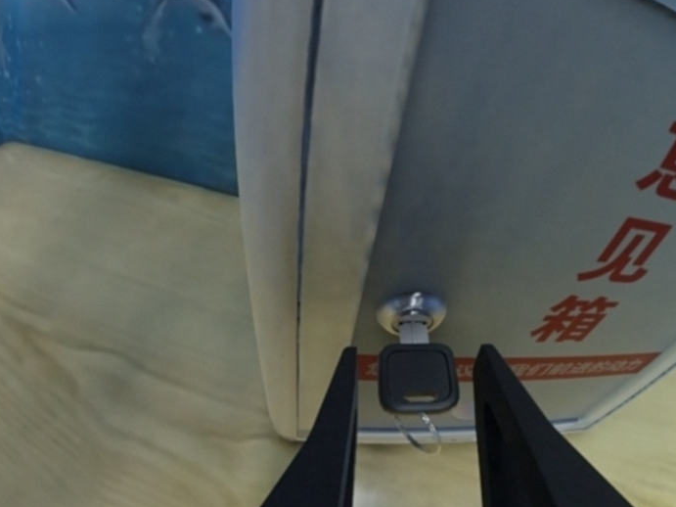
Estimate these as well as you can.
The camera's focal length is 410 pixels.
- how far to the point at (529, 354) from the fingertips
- The fingertips are 6.0 cm from the point at (529, 354).
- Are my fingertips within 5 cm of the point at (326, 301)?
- yes
